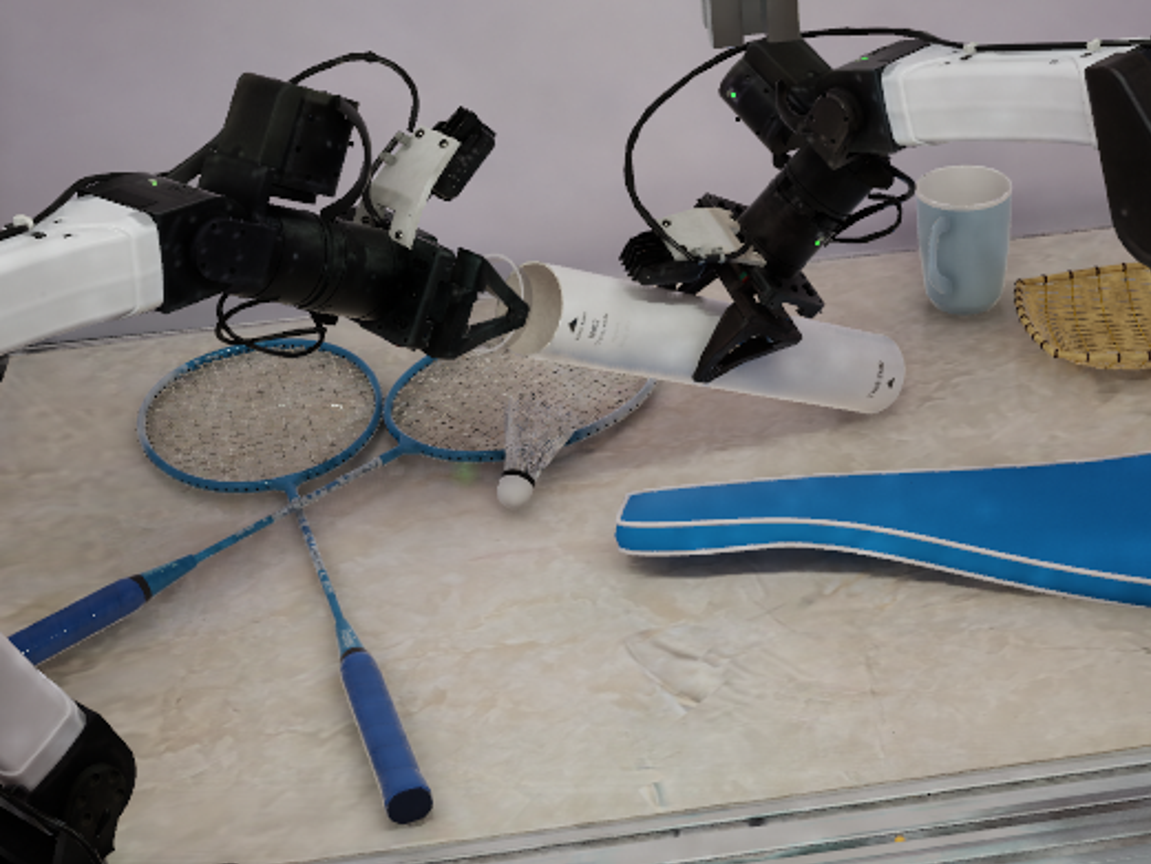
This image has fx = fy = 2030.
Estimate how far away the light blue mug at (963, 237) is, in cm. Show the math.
Physical size ~ 13.2 cm
Edge pixels: (963, 166), (963, 315)
Size in the image = 315 - 166 = 149 px
Distance = focal length * physical size / size in the image = 2030 * 13.2 / 149 = 179.8 cm
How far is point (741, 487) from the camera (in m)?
1.51
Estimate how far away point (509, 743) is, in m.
1.33
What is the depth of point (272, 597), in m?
1.49
